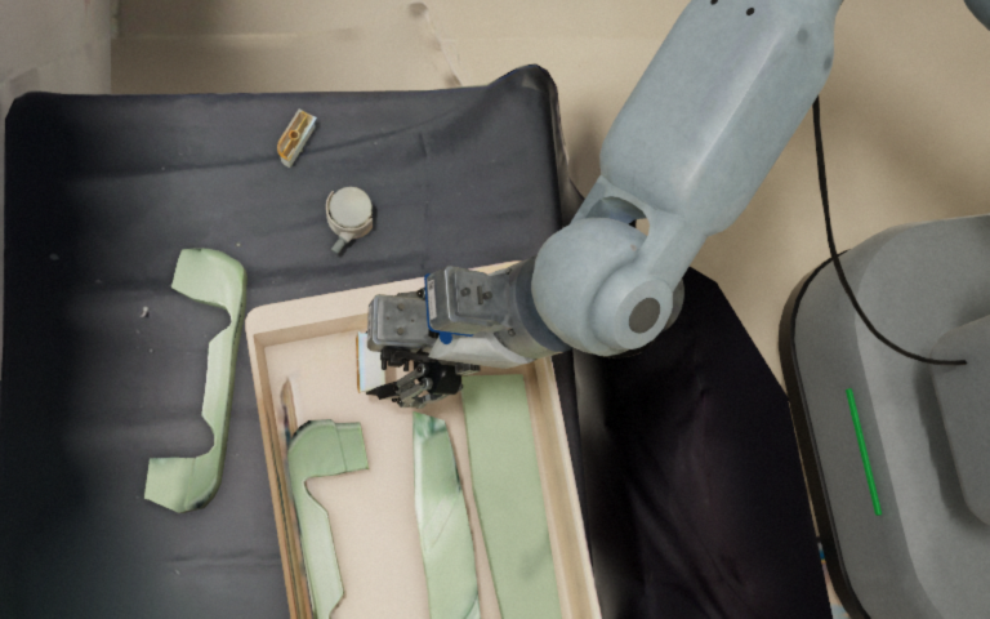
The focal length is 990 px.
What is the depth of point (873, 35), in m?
1.659
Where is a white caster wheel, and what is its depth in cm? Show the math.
Position in the image: (355, 223)
Edge pixels: (347, 187), (350, 239)
Apparent size = sqrt((350 - 347)^2 + (239 - 187)^2) = 52 px
Physical size: about 5.3 cm
Depth = focal length * physical size / apparent size = 990 * 5.3 / 52 = 100.9 cm
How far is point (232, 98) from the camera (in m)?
1.059
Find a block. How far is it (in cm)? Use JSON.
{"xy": [303, 127], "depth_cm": 104.6}
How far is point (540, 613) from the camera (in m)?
0.953
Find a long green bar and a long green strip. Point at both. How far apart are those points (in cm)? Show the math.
Long green bar: at (514, 515), depth: about 96.9 cm
Long green strip: at (436, 458), depth: about 94.8 cm
Difference in the image plane: about 9.6 cm
Depth difference = 96.9 - 94.8 = 2.1 cm
Total distance = sqrt(difference in the image plane^2 + depth difference^2) = sqrt(9.6^2 + 2.1^2) = 9.8 cm
